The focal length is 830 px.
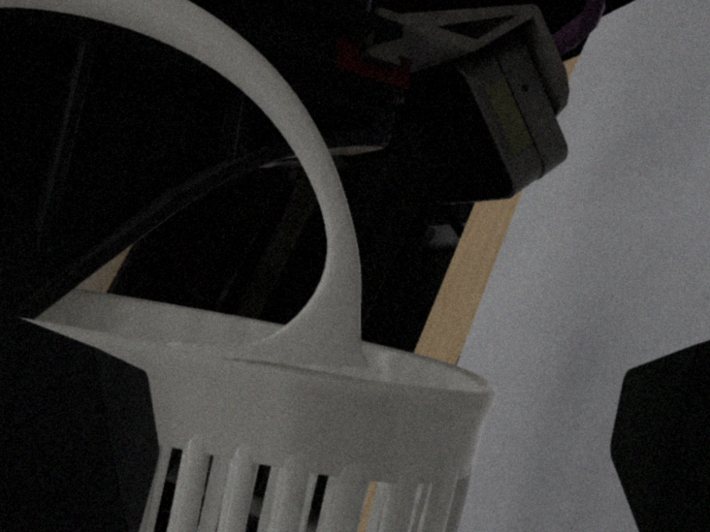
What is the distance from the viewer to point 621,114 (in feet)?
1.575

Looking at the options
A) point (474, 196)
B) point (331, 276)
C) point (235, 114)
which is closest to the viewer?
point (331, 276)

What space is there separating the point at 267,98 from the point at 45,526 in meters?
0.062

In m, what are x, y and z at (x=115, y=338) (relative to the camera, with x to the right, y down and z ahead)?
(-0.032, 0.010, 0.111)

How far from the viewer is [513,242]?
1.671 ft

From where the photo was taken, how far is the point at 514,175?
0.225 m

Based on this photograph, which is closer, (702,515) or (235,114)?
(702,515)

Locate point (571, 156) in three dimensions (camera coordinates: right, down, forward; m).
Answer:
(0.131, -0.066, 0.502)

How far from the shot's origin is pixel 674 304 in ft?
1.230

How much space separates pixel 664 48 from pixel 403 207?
79.2 cm

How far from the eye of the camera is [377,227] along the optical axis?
4.269ft

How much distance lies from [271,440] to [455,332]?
1.515 feet

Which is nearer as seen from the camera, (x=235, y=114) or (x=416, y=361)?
(x=416, y=361)

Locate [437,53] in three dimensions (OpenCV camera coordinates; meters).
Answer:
(0.022, -0.056, 0.217)

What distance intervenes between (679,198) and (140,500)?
373 mm

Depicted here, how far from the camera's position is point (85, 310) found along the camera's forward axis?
19.6cm

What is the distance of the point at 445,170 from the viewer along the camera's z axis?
0.246 meters

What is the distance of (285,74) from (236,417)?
4.31 inches

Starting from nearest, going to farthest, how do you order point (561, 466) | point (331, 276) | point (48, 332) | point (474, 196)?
point (48, 332) → point (331, 276) → point (474, 196) → point (561, 466)

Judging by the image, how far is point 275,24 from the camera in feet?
0.621

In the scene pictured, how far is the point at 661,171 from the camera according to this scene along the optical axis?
0.427 m

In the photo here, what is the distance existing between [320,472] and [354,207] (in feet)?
4.311

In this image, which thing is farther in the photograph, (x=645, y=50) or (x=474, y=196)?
(x=645, y=50)
